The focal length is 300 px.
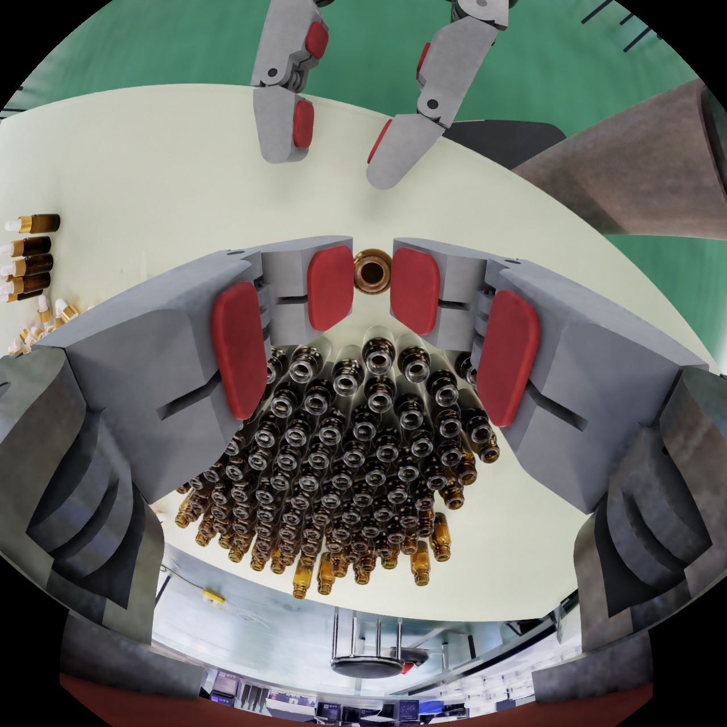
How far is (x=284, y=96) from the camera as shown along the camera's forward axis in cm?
11.9

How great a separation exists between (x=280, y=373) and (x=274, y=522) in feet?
0.542

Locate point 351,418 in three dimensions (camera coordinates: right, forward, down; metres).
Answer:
(-0.009, 0.221, 0.041)

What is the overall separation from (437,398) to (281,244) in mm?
137

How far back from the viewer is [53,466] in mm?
20

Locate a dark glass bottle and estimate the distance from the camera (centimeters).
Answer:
[442, 387], 19.3 centimeters

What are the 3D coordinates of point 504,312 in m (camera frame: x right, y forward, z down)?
(0.032, 0.063, -0.011)

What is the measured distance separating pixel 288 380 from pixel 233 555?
0.757 feet

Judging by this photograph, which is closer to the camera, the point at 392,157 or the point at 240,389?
the point at 240,389

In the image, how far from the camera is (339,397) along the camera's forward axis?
24.1cm

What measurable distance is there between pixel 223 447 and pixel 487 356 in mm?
67

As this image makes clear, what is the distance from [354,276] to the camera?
0.130 meters

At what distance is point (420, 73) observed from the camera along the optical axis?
10.4 cm

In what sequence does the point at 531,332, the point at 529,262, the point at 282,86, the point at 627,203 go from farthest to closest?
the point at 627,203
the point at 282,86
the point at 529,262
the point at 531,332

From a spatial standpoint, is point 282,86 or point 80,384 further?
point 282,86

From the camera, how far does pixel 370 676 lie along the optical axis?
73.4cm

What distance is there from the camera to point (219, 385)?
0.192 ft

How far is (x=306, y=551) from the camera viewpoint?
10.17 inches
